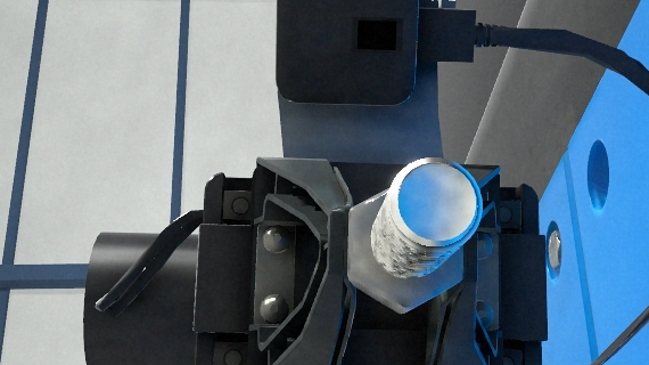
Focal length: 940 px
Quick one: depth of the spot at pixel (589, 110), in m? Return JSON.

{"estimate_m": 0.543}

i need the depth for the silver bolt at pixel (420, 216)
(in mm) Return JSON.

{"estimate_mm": 151}

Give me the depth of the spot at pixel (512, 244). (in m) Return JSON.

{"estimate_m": 0.275}

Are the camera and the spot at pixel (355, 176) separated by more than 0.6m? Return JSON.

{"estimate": false}

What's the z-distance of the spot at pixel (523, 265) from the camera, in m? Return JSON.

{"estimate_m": 0.273}

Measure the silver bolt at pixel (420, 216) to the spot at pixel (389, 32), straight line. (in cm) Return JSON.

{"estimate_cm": 15.7}

